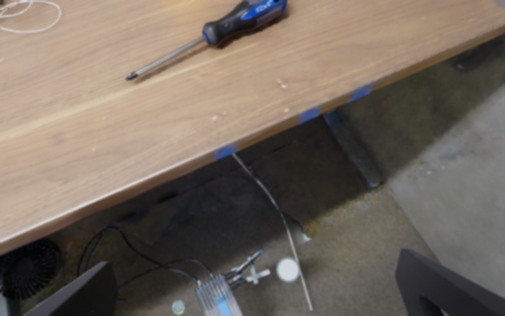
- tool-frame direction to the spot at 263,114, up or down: Down.
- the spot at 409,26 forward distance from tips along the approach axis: 12.8 inches.
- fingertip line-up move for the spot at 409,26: Right: 8.0 inches and up: 2.4 inches.
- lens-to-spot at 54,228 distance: 11.5 inches.
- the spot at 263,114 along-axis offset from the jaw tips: 9.1 inches.
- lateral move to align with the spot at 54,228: Left: 7.3 inches.
